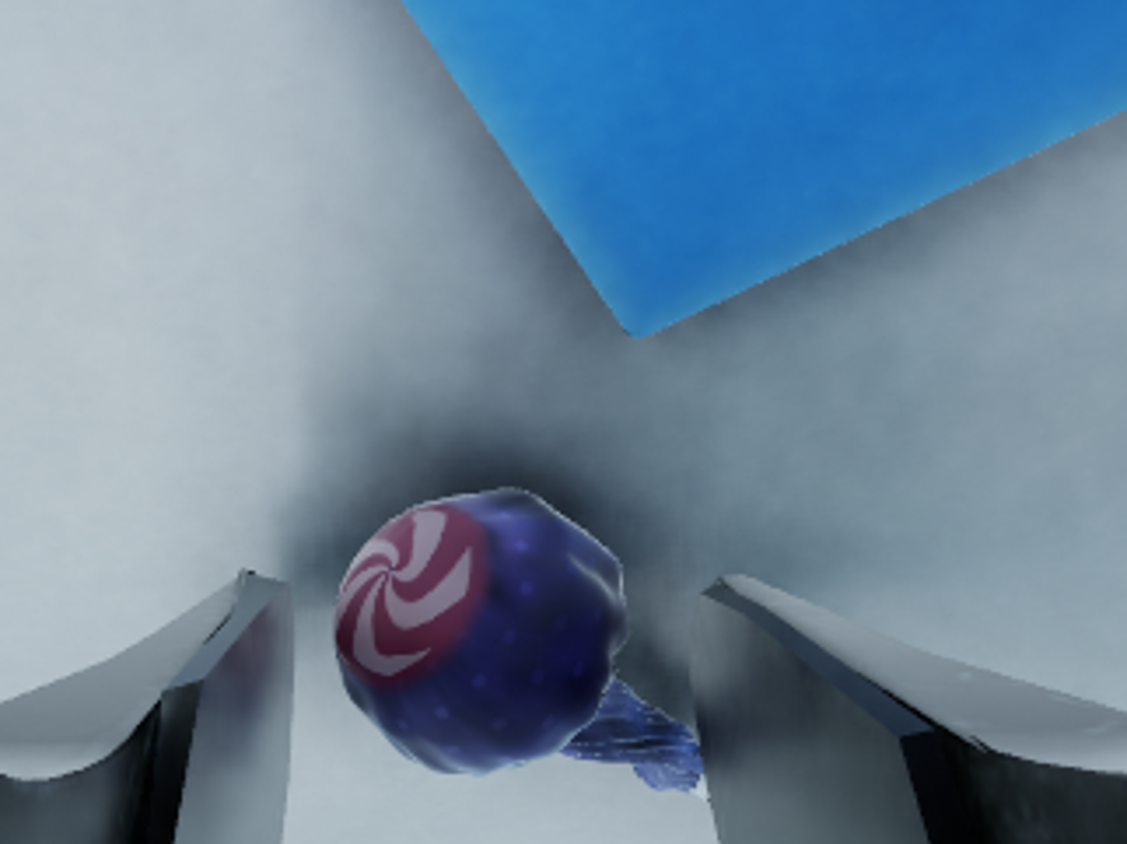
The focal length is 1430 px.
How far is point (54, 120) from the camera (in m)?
0.122
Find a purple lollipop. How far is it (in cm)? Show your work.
Pixel: (495, 632)
Edges: (515, 766), (542, 501)
Size in pixels = sqrt((542 - 515)^2 + (766 - 501)^2) = 266 px
Physical size ≈ 2.4 cm
Depth = focal length * physical size / size in pixels = 1430 * 2.4 / 266 = 12.9 cm
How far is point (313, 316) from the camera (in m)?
0.133
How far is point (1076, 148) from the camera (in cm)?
12.1
